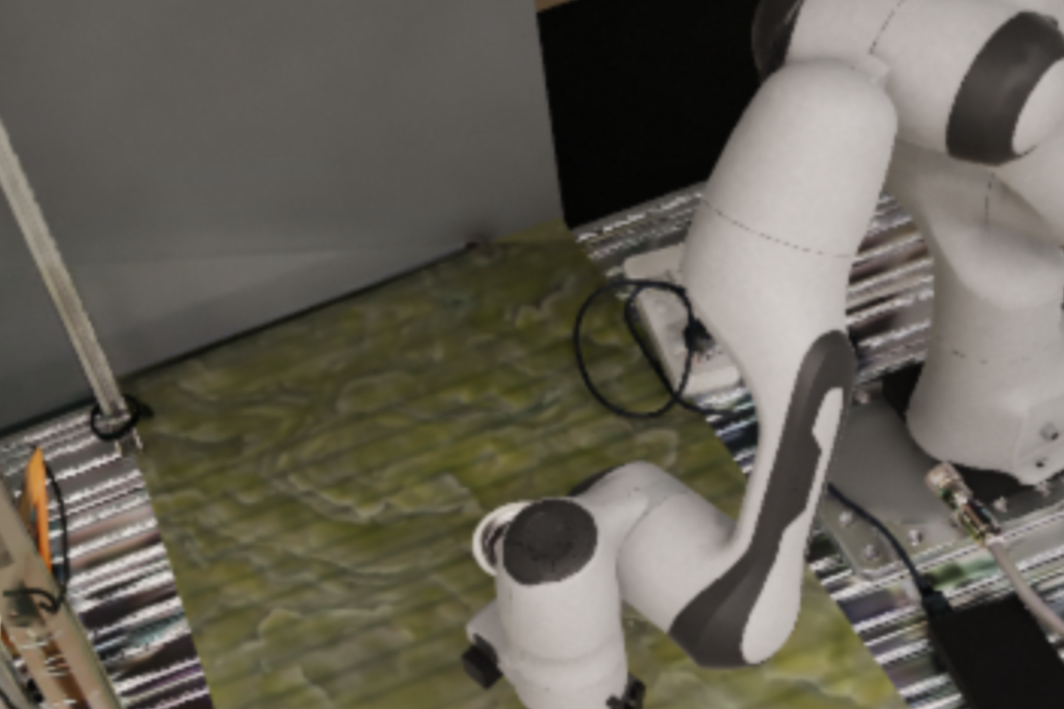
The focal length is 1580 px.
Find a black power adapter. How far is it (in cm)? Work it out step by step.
Location: (1013, 655)
Endpoints: (958, 690), (1048, 636)
Span in pixels = sqrt((1048 - 958)^2 + (690 - 636)^2) = 105 px
True span: about 9.5 cm
Distance = focal length * true span / span in pixels = 1580 * 9.5 / 105 = 143.0 cm
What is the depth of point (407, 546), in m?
1.684
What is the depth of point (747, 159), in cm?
104.5
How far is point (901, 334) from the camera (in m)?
1.748
